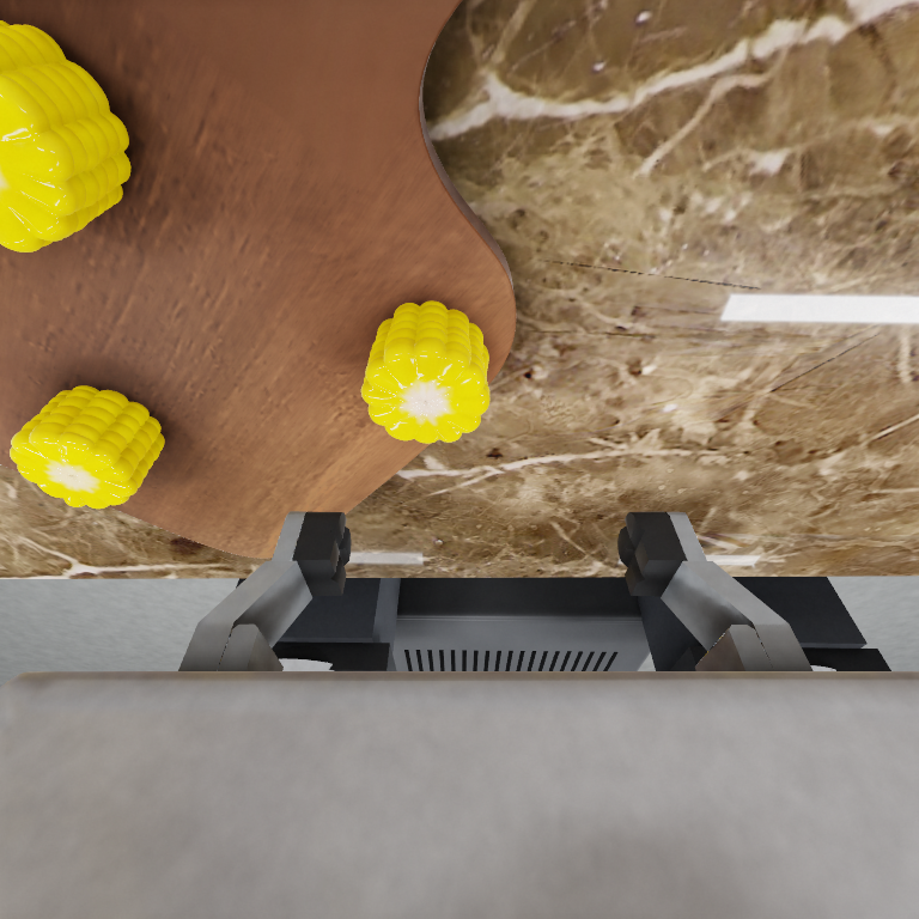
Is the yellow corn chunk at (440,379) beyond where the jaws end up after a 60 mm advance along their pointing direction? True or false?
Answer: false
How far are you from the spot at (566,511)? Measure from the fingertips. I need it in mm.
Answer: 165 mm
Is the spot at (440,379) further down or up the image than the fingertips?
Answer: up
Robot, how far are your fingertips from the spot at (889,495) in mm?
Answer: 282 mm
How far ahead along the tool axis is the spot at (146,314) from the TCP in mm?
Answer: 83 mm
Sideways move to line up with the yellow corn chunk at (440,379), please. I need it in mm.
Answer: left by 14 mm
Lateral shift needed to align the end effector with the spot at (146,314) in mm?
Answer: left by 126 mm
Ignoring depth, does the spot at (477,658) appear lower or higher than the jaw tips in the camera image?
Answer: lower
